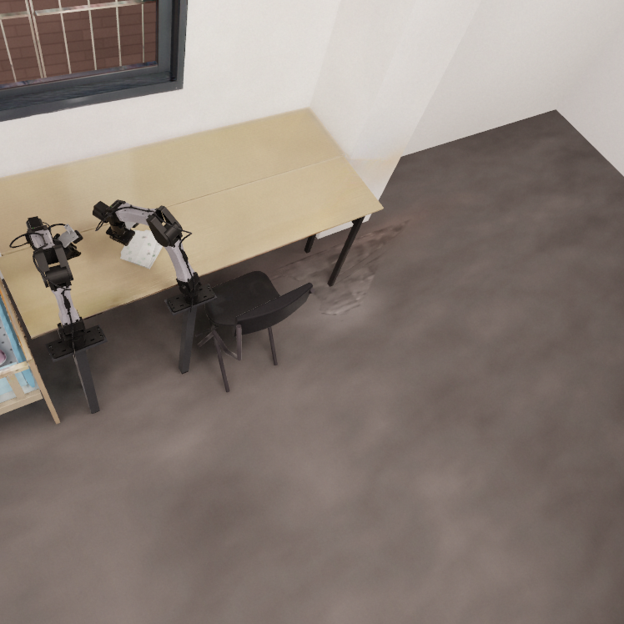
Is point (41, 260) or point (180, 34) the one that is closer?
point (41, 260)

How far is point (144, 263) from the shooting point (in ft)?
7.756

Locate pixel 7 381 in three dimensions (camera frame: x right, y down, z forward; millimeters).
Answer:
(-1229, 281, 2167)

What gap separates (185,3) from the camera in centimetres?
222.2

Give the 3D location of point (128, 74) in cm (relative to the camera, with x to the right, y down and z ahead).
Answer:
(-83.6, -107.6, 243.4)

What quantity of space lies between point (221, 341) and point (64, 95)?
50.12 inches

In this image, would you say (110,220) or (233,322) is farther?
(233,322)

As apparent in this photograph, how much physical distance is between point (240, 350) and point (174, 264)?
0.481 metres

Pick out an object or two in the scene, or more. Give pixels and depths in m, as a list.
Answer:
- wooden crib [22,394]: 2.246 m
- window [44,99]: 2.252 m
- chair [261,308]: 2.306 m

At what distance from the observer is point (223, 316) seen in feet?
8.755

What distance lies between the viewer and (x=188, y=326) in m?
2.494

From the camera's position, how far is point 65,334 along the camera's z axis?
202.9cm

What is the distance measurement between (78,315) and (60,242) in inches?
12.85

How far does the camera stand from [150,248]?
2401 mm

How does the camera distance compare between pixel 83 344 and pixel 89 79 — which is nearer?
pixel 83 344

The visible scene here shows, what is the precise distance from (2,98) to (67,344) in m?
1.056

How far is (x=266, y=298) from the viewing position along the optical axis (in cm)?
278.5

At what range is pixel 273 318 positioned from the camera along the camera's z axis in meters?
2.367
